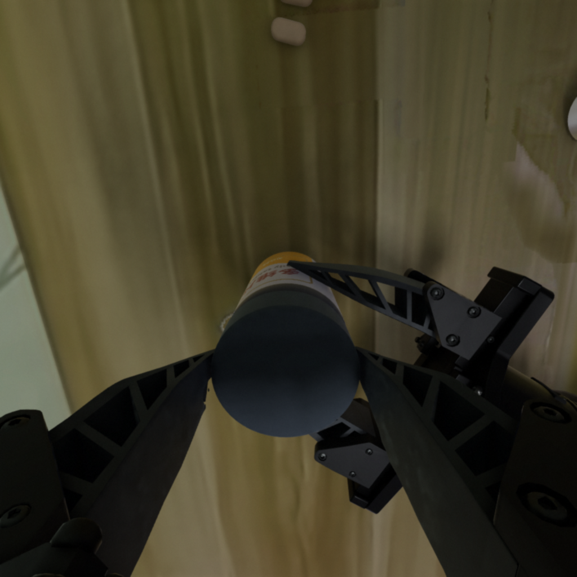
[request] Say the move that gets the fingers lined up with the pill located at (278, 27).
[reply] Left by 0.2 inches / up by 5.7 inches.
[request] The pill located at (278, 27): still ahead of the fingertips after they advance 2 inches in the direction they face?
[reply] Yes.
